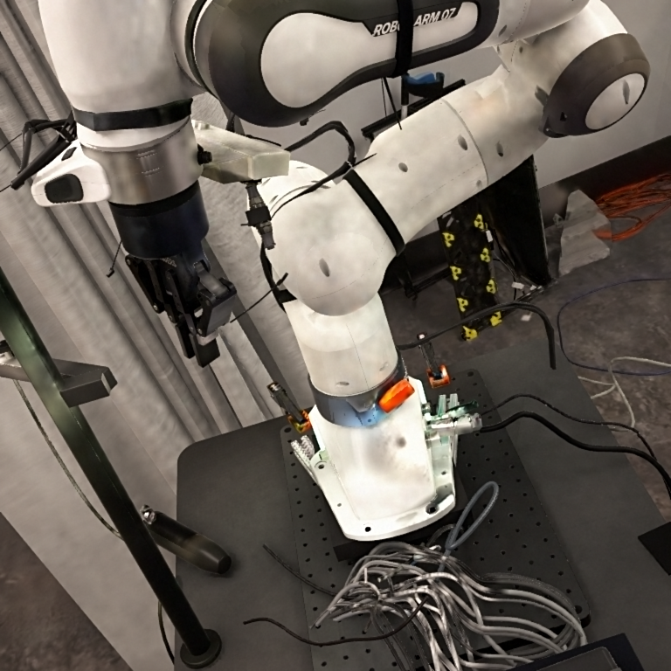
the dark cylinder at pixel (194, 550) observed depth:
114.5 cm
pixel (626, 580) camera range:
98.6 cm
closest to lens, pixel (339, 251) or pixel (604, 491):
pixel (339, 251)
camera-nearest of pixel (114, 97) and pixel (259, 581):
pixel (114, 97)
